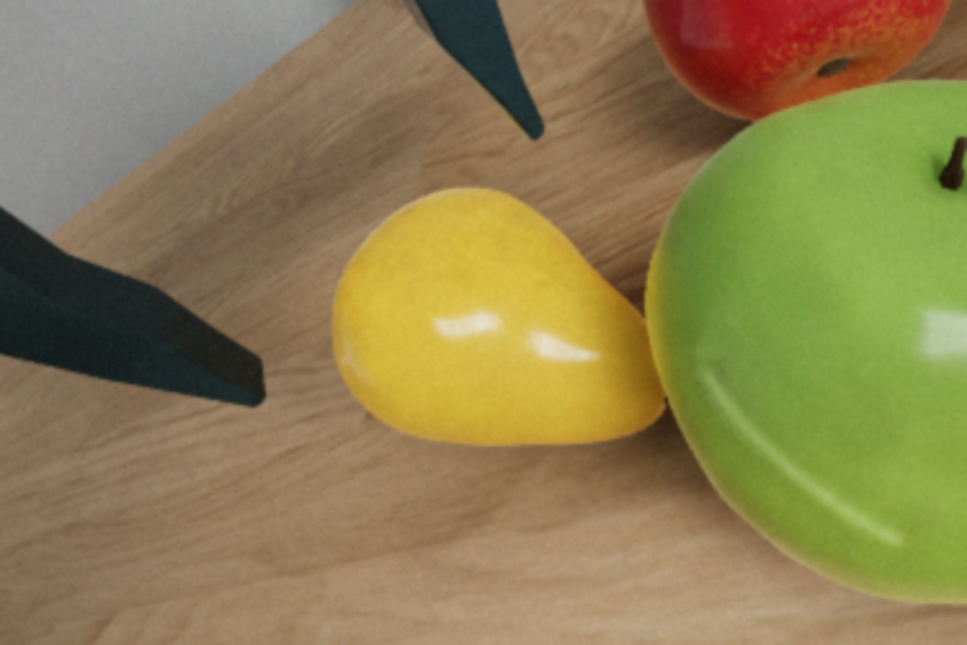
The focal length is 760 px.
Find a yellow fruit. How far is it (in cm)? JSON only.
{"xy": [511, 290], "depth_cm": 17.7}
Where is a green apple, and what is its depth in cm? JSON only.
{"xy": [952, 313], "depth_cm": 8.6}
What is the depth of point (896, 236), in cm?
9.2
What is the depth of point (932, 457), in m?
0.09
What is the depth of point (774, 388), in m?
0.10
